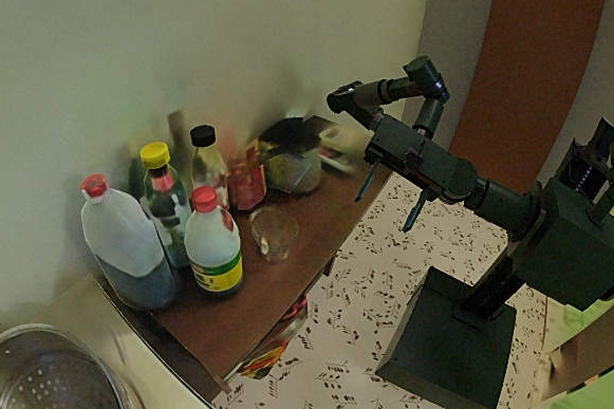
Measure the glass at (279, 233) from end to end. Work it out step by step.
True span: about 9.1 cm
Edge pixels: (251, 233), (298, 233)
Span in the image = 298 - 251 = 47 px
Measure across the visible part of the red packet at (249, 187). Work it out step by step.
True span: about 6.3 cm
Edge pixels: (237, 187), (266, 187)
Span in the image = 266 - 237 = 29 px
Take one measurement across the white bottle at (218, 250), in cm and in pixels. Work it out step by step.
True span: about 8.2 cm
Edge pixels: (188, 256), (240, 246)
Span in the image = sqrt((240 - 188)^2 + (256 - 246)^2) = 53 px
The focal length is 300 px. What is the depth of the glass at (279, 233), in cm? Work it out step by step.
Depth = focal length * true span / span in the image = 300 * 9.1 / 47 = 58.1 cm
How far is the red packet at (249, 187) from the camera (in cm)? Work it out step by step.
Depth = focal length * true span / span in the image = 300 * 6.3 / 29 = 65.2 cm
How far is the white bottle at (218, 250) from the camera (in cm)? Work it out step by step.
Depth = focal length * true span / span in the image = 300 * 8.2 / 53 = 46.4 cm
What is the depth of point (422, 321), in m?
1.007
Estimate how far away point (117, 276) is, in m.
0.400
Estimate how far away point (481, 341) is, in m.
0.911
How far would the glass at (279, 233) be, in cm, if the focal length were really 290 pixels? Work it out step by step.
Depth = focal length * true span / span in the image = 290 * 9.1 / 47 = 56.1 cm
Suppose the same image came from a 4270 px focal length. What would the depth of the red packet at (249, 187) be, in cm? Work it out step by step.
Depth = focal length * true span / span in the image = 4270 * 6.3 / 29 = 927.6 cm
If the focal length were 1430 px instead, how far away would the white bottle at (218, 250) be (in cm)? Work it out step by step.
Depth = focal length * true span / span in the image = 1430 * 8.2 / 53 = 221.2 cm
